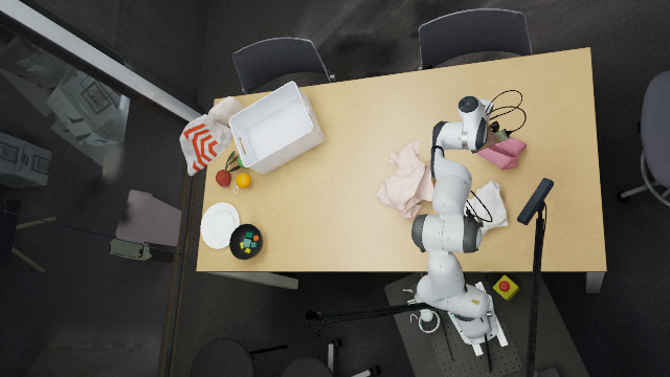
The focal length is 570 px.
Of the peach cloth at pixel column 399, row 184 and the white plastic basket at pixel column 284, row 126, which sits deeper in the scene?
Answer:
the white plastic basket
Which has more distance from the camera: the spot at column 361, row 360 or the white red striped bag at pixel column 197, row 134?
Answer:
the spot at column 361, row 360
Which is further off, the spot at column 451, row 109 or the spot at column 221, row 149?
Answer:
the spot at column 221, row 149
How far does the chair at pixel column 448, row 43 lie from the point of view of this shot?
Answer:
2.57 metres
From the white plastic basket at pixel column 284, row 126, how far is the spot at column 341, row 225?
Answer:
0.60 metres
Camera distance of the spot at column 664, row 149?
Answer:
2.34 metres
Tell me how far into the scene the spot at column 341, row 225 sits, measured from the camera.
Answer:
2.57 metres
